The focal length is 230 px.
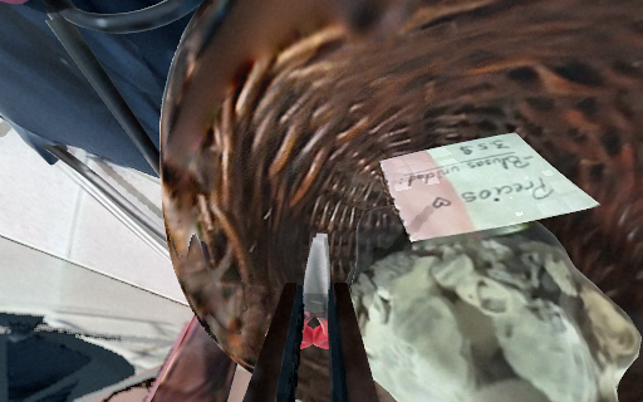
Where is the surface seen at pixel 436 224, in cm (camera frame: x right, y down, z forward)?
(7.0, 1.4, 14.4)

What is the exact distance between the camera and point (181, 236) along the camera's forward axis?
154 mm

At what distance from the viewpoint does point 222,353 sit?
10.04 inches

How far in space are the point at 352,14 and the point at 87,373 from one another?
361mm

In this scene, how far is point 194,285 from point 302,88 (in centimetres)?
15.8

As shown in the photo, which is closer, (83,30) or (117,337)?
(83,30)

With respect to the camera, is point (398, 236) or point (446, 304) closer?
point (446, 304)

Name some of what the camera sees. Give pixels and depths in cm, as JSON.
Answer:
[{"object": "dark grey hanger", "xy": [155, 19], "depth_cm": 8.7}]

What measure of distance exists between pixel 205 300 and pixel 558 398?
0.214 m

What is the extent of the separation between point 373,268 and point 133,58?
0.611ft

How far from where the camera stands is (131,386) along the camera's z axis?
228mm

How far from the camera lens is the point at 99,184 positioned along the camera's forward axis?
20.2cm

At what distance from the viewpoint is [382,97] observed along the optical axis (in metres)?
0.161

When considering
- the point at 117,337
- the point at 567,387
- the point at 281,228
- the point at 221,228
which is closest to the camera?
the point at 567,387

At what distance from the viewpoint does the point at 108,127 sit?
0.500 feet

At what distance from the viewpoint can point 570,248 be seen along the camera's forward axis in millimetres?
227

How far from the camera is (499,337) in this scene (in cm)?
11.8

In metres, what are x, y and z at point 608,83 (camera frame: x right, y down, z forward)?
(0.178, -0.073, 0.146)
